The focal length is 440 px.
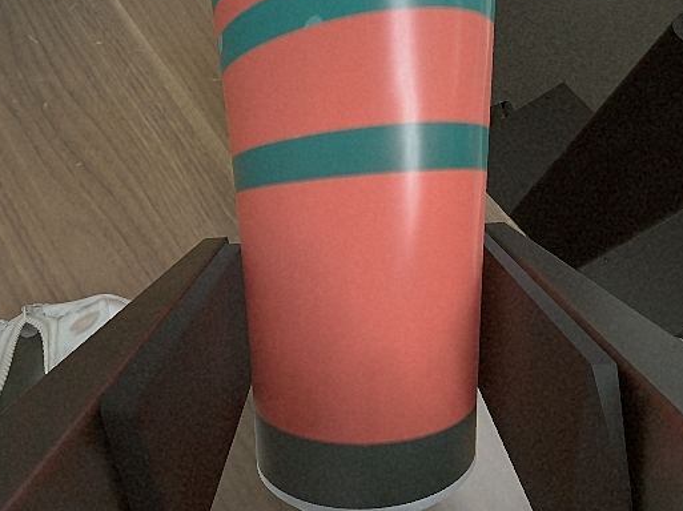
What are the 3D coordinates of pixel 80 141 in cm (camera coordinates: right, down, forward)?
(-16.4, -7.1, 27.3)

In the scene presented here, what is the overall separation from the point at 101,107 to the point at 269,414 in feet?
0.944

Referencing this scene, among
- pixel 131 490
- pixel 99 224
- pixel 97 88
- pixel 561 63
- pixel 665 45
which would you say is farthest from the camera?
pixel 561 63

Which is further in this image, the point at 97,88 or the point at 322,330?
the point at 97,88

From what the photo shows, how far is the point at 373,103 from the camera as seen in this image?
0.167ft

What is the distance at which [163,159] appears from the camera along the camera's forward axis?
267mm

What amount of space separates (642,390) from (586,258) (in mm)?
675

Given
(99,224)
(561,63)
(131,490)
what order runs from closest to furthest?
(131,490)
(99,224)
(561,63)

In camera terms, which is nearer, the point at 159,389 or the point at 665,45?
the point at 159,389

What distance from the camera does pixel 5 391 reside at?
0.225 m

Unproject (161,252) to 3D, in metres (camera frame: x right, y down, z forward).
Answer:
(-0.103, -0.002, 0.249)

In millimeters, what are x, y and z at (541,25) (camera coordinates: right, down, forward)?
(629, -724, 1376)

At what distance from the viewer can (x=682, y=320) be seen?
82.0 cm

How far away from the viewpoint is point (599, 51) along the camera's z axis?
1340mm

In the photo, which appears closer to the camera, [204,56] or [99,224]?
[99,224]

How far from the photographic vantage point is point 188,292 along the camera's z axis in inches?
2.17

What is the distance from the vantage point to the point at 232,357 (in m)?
0.063

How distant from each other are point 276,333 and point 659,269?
101.2 centimetres

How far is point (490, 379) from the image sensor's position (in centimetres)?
6.3

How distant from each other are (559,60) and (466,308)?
1555 mm

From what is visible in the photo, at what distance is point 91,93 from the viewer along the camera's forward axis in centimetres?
28.4

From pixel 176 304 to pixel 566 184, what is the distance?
2.024ft

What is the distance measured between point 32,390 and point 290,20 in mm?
49
